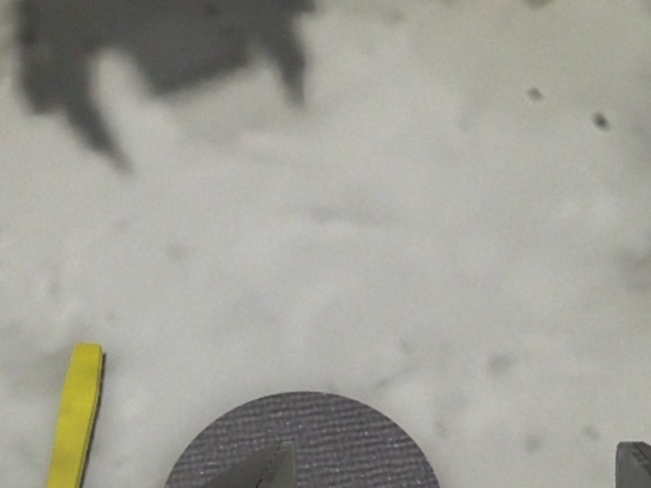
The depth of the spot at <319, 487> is 46 cm.
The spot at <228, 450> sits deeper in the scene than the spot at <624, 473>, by 34 cm.
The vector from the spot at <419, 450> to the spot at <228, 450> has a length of 7 cm.
